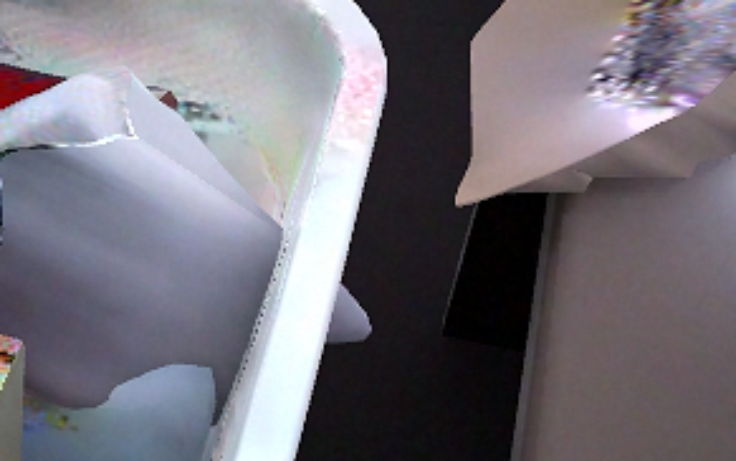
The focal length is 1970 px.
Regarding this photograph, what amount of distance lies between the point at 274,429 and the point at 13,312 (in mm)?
158

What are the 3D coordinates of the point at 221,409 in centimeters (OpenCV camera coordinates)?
(-7.6, 9.3, 102.2)

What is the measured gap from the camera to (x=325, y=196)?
3.170ft

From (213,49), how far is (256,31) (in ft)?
0.093

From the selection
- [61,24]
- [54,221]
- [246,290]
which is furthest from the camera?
[61,24]

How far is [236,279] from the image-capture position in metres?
1.007

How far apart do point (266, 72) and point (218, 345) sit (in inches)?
7.11

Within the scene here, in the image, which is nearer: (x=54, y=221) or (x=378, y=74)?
(x=54, y=221)

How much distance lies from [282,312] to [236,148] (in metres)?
0.253

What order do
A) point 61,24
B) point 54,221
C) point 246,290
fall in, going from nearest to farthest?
point 54,221 → point 246,290 → point 61,24

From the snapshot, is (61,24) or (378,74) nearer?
(378,74)

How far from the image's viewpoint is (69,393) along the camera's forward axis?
958 millimetres

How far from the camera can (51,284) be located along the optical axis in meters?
0.942

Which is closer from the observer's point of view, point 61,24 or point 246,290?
point 246,290

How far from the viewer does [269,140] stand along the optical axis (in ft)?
3.697

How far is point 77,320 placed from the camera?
95.1cm

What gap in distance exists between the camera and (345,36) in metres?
1.054

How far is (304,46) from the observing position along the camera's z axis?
1.082 metres

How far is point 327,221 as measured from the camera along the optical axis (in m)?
0.954

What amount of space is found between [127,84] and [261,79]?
4.26 inches

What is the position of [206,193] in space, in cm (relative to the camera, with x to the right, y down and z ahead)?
(-8.2, -1.9, 100.2)

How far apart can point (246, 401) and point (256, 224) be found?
169 mm

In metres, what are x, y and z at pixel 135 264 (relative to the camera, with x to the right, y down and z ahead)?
(-0.114, 0.017, 0.966)
